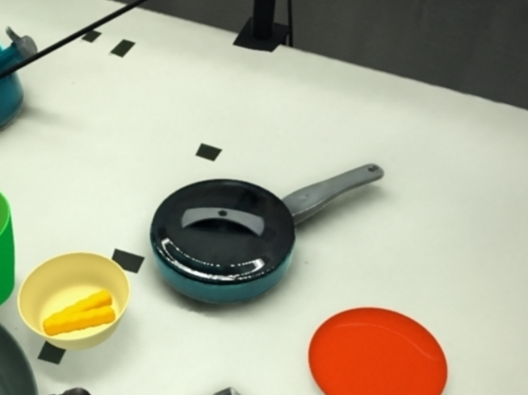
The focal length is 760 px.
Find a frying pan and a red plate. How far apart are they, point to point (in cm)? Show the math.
Frying pan: at (207, 247), depth ≈ 57.9 cm
Red plate: at (366, 351), depth ≈ 55.3 cm
Offset across the image ≈ 13.8 cm
Depth offset = 57.9 − 55.3 = 2.6 cm
Total distance = √(offset across the image² + depth offset²) = √(13.8² + 2.6²) = 14.0 cm
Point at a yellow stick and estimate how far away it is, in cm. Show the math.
Location: (72, 321)
Edge pixels: (43, 328), (114, 313)
Span in pixels = √((114 − 43)² + (328 − 313)²) = 73 px
Physical span ≈ 5.3 cm
Distance from the camera = focal length × physical span ÷ span in pixels = 760 × 5.3 ÷ 73 = 55.2 cm
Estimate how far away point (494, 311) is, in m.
0.576
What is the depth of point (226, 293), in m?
0.574
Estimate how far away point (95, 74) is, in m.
0.779
